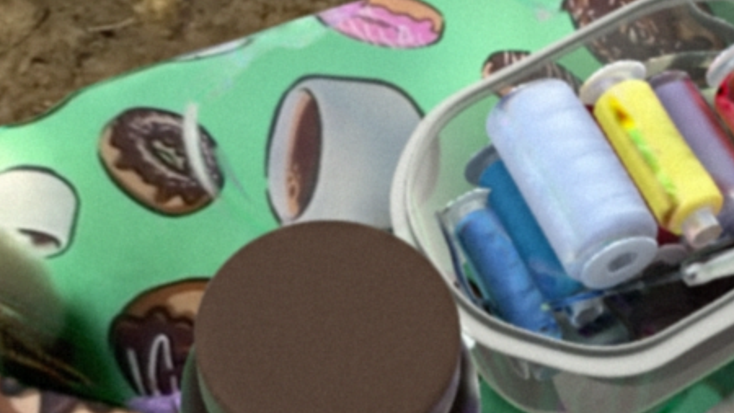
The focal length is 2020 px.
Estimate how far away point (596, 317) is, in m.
0.612
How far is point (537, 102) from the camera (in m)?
0.618
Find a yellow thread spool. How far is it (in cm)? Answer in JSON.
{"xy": [627, 124], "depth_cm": 62.7}
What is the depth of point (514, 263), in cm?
62.1
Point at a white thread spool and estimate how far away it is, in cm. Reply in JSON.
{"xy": [558, 164], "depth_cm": 60.4}
